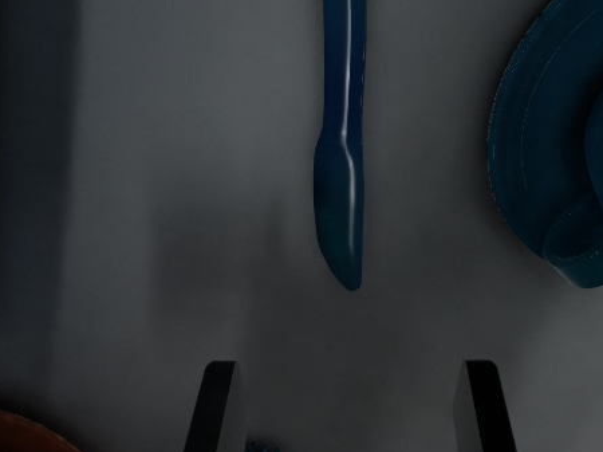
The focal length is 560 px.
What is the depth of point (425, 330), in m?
0.216
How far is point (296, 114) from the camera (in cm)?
17.2
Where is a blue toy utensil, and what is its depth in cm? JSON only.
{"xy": [338, 146], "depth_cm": 17.4}
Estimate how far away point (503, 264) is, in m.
0.201
